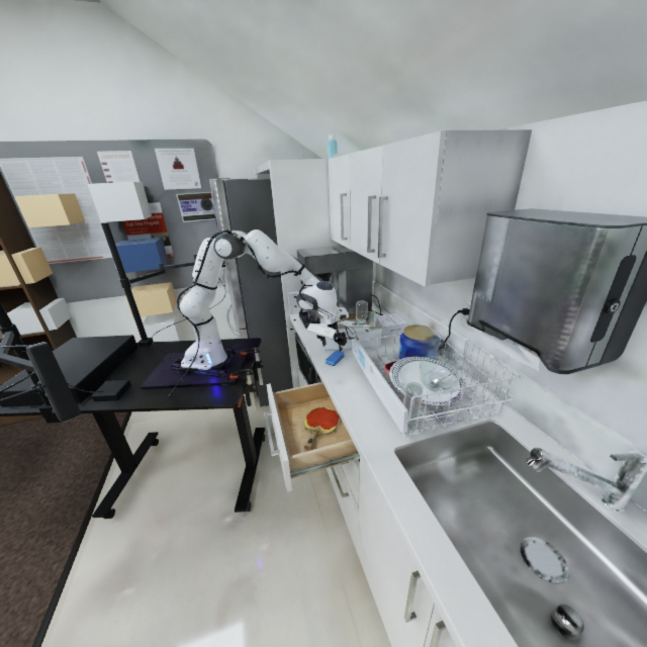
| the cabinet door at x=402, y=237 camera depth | 4 ft |
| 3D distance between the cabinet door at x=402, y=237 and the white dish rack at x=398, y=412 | 2 ft |
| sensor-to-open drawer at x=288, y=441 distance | 4 ft |
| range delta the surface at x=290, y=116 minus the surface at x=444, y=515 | 4 ft |
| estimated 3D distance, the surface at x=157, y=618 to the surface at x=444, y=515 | 4 ft |
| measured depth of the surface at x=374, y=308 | 7 ft |
